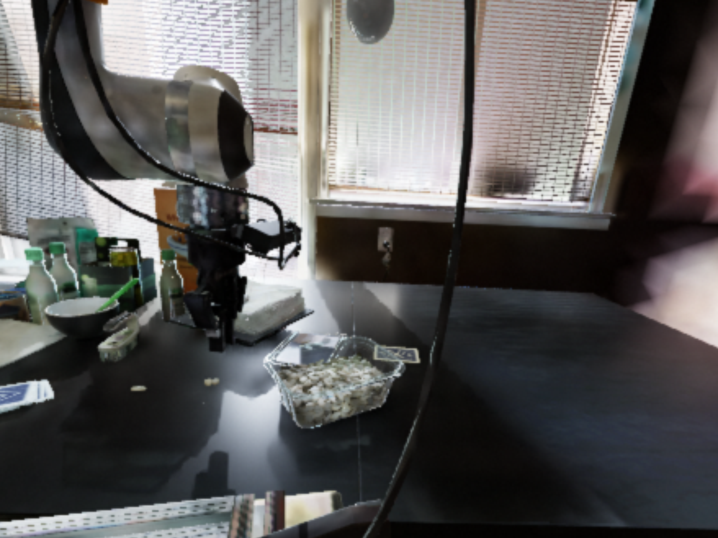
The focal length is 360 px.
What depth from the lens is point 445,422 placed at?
19.80 inches

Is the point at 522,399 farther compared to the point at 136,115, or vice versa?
the point at 522,399

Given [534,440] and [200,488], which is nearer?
[200,488]

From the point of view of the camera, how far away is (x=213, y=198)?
0.453m

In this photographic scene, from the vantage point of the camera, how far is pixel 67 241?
0.892 metres

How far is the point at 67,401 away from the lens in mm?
507

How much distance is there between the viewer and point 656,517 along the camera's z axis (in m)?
0.359

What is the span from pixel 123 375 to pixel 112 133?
16.47 inches

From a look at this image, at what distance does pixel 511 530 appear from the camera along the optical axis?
0.344 meters

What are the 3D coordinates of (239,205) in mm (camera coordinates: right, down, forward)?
(-153, -76, 475)

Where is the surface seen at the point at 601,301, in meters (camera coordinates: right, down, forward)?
(0.814, 0.123, 1.200)

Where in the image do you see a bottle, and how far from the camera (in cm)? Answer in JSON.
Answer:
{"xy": [44, 288], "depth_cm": 72.9}

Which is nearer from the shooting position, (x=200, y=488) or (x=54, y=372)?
(x=200, y=488)

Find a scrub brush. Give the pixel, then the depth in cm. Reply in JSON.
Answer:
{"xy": [130, 336], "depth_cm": 67.0}

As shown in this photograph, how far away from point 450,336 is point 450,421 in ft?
1.104

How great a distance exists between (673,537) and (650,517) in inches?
0.97

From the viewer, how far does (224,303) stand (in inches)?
19.57

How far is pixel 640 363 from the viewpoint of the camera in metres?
0.735

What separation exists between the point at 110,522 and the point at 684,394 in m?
0.842
